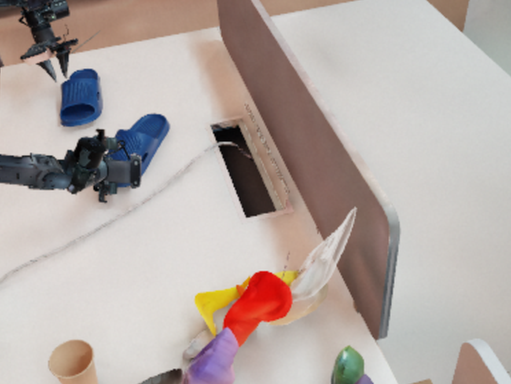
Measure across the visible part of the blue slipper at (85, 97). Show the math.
Real span ≈ 11.2 cm
Edge pixels: (62, 97), (103, 97)
Span in the image = 103 - 62 = 41 px
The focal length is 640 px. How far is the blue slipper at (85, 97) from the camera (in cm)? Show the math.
Distance = focal length · real span / span in the image = 640 · 11.2 / 41 = 174.8 cm
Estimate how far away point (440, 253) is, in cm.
133.3
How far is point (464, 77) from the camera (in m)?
1.802
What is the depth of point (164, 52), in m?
2.021
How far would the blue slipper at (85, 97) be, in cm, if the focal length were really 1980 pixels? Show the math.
Distance = focal length · real span / span in the image = 1980 · 11.2 / 41 = 540.9 cm
